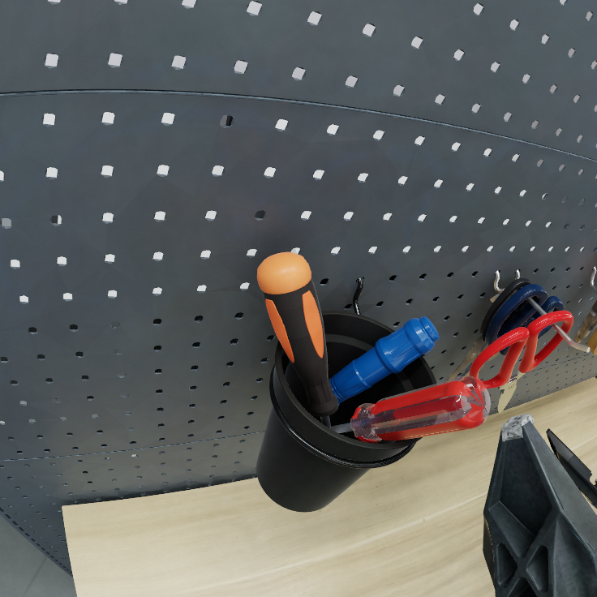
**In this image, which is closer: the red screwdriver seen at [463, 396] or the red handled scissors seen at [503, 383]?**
red screwdriver

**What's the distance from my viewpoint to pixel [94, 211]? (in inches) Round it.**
8

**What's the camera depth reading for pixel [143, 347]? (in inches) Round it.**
11

